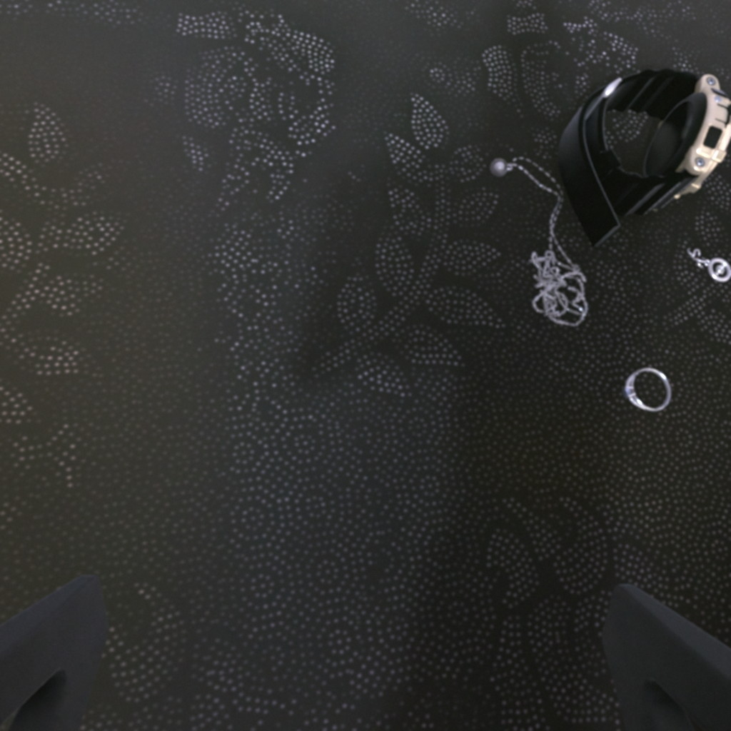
<question>What is the depth value of the surface at 624,652?</question>
<answer>9.9cm</answer>
<question>Depth-wise, the surface at 83,613 or the surface at 598,119: which comes first?</question>
<answer>The surface at 83,613</answer>
<question>How far away does the silver chain necklace @ 546,280 sit from the point where this was shot?</question>
<answer>26.5cm</answer>
<question>From the surface at 83,613, how far is the silver chain necklace @ 546,280?</question>
<answer>22.8cm</answer>
<question>How far does the camera sit from the silver ring @ 627,394?</question>
<answer>25.6cm</answer>
<question>Do you think the surface at 631,400 or the surface at 86,642 is closer to the camera?</question>
<answer>The surface at 86,642</answer>
<question>How far off is the surface at 654,155 from whoever took this picture?</question>
<answer>28.0cm</answer>
<question>If I drew a straight line from the silver ring @ 627,394 to the surface at 654,155, how long would it be?</question>
<answer>12.0cm</answer>
